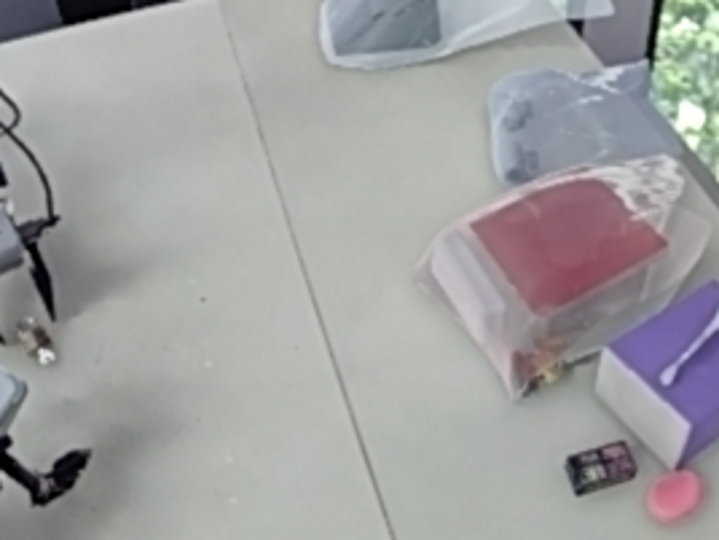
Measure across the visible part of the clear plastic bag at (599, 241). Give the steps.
Actual span ~ 21.8 cm
Edge pixels: (459, 324), (678, 195)
Apparent span = sqrt((678 - 459)**2 + (324 - 195)**2) = 254 px
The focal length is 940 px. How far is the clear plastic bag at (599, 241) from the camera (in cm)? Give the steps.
Distance from the camera = focal length * actual span / apparent span = 940 * 21.8 / 254 = 80.7 cm
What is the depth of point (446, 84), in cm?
104.3
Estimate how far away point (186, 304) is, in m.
0.837
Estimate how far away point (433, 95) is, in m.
1.031
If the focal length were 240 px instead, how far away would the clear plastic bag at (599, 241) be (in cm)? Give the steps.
Distance from the camera = focal length * actual span / apparent span = 240 * 21.8 / 254 = 20.6 cm
